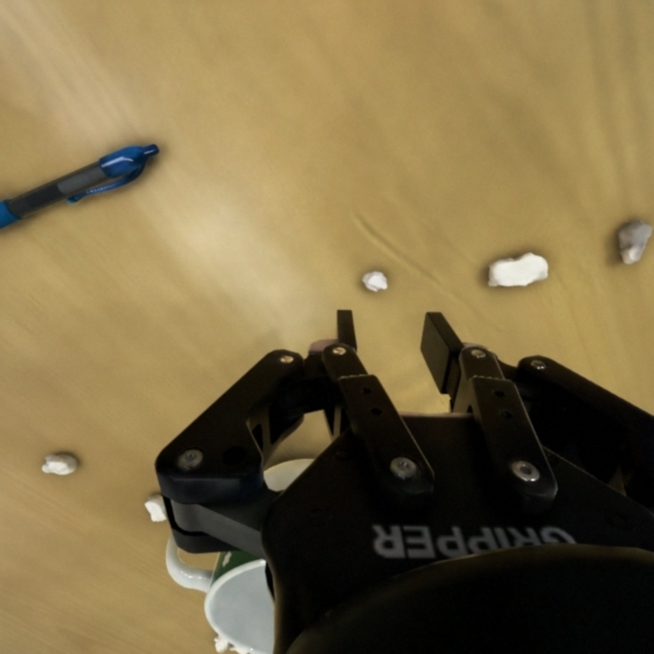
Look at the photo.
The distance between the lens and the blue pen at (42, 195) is 7.1 in.
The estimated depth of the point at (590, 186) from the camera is 7.4 in.
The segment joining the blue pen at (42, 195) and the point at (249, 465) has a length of 7.5 in.
